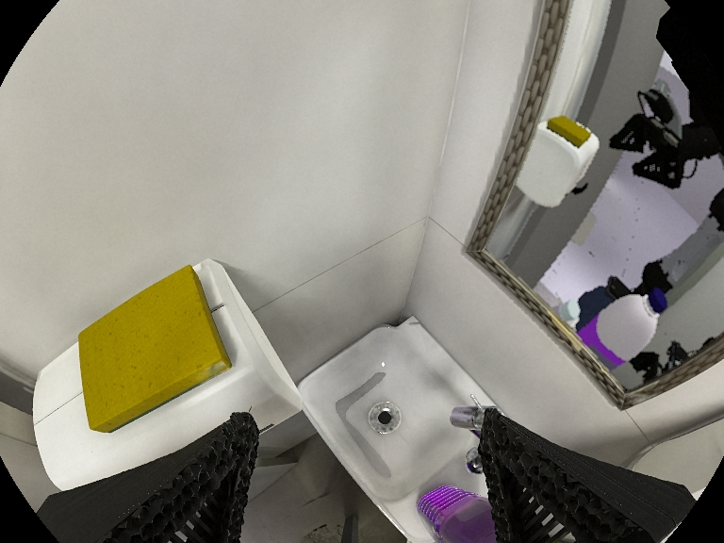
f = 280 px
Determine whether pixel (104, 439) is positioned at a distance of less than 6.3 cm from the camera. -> No
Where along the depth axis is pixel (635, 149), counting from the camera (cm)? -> 12.1 cm
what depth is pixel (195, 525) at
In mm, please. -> 45 mm
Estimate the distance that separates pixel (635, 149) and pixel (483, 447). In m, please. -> 0.225 m
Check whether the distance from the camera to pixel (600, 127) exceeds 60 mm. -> Yes
